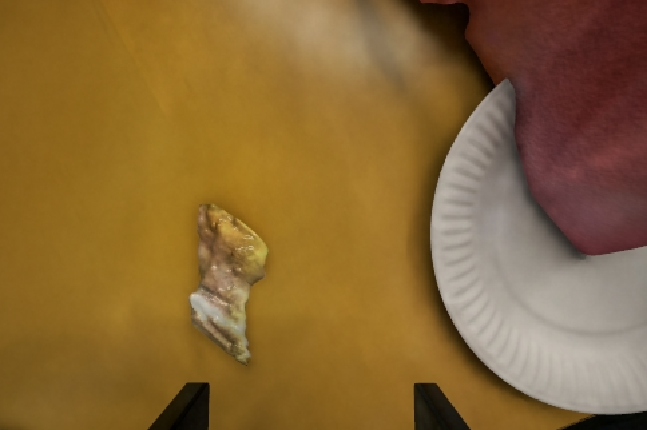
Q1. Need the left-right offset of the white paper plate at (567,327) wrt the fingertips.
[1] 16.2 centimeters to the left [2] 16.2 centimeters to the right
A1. 2

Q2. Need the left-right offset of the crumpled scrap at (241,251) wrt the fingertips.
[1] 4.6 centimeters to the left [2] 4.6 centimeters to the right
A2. 1

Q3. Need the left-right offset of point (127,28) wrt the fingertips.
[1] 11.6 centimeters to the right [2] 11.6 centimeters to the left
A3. 2

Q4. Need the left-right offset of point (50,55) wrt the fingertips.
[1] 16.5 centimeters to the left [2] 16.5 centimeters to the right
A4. 1

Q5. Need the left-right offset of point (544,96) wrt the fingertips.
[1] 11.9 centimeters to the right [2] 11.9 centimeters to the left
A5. 1

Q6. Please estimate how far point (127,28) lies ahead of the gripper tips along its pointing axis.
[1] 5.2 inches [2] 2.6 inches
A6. 2

